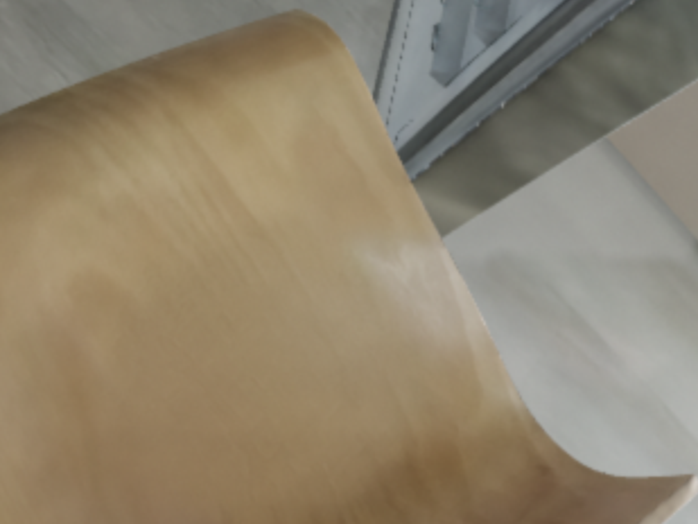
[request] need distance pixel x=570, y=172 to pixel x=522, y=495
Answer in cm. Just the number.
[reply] 92.4
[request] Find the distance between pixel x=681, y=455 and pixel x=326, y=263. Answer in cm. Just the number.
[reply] 99.3
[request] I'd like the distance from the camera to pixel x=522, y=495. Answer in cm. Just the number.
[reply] 48.8
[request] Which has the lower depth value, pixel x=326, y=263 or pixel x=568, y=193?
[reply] pixel x=326, y=263
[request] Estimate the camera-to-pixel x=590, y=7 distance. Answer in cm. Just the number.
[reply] 57.1
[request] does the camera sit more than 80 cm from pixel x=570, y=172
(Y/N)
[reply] Y
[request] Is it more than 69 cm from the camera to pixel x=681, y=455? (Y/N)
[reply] Y
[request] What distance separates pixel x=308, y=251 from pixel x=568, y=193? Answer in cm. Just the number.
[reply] 89.9
